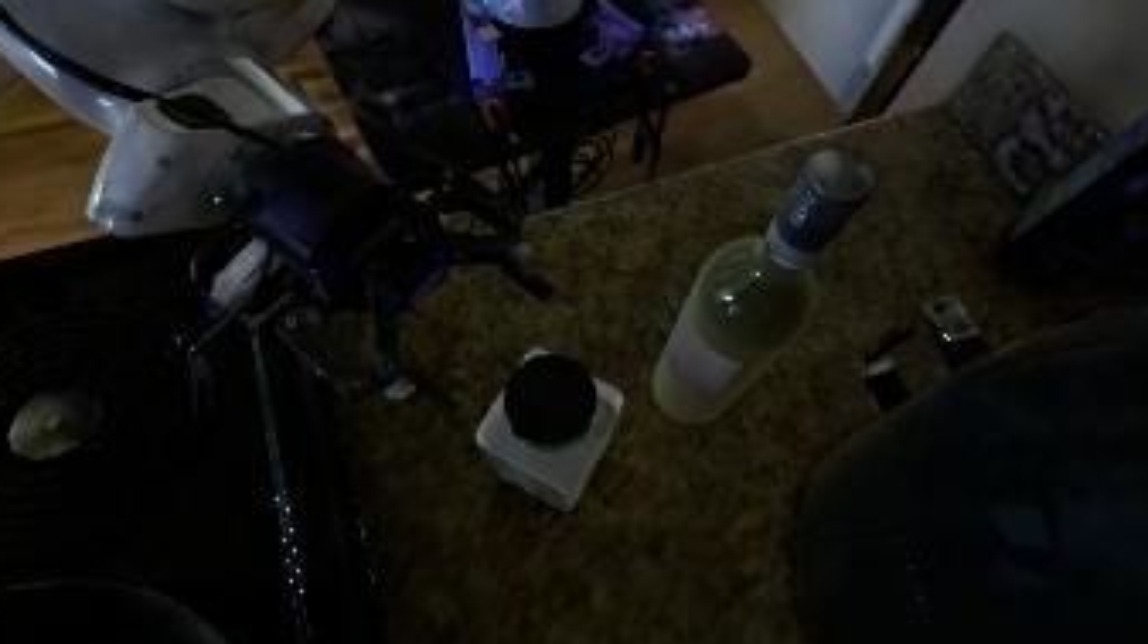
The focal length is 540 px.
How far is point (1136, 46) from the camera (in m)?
0.540
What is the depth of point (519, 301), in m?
0.526
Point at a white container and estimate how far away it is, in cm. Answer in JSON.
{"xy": [539, 468], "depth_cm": 33.5}
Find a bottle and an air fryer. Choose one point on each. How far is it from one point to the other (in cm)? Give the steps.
Bottle: at (734, 284), depth ≈ 30.7 cm
Air fryer: at (863, 478), depth ≈ 36.1 cm
Gap in the image plane ≈ 16.0 cm
Depth gap = 36.1 - 30.7 = 5.4 cm
Straight-line distance = sqrt(gap in the image plane^2 + depth gap^2) = sqrt(16.0^2 + 5.4^2) = 16.9 cm
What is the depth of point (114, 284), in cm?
43.6
